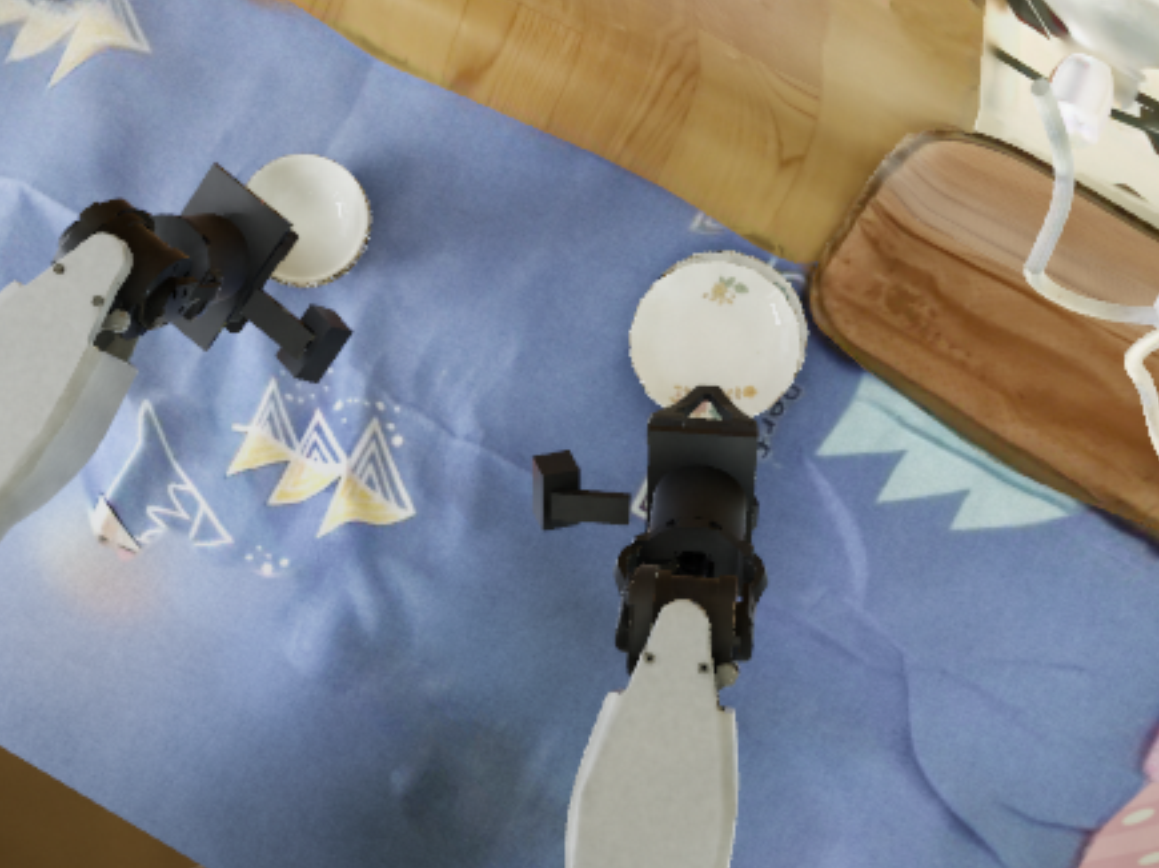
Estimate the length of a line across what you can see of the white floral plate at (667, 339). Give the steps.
Real span ≈ 11.4 cm
Edges: (631, 326), (801, 347)
Apparent span = √((801 - 631)² + (347 - 326)²) = 171 px
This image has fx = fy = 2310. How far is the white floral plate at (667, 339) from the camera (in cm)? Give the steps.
Depth = focal length · real span / apparent span = 2310 · 11.4 / 171 = 154.0 cm
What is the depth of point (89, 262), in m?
1.319
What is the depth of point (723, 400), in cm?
146.1
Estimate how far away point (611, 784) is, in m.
1.264
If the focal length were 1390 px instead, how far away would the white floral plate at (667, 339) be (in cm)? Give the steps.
Depth = focal length · real span / apparent span = 1390 · 11.4 / 171 = 92.7 cm
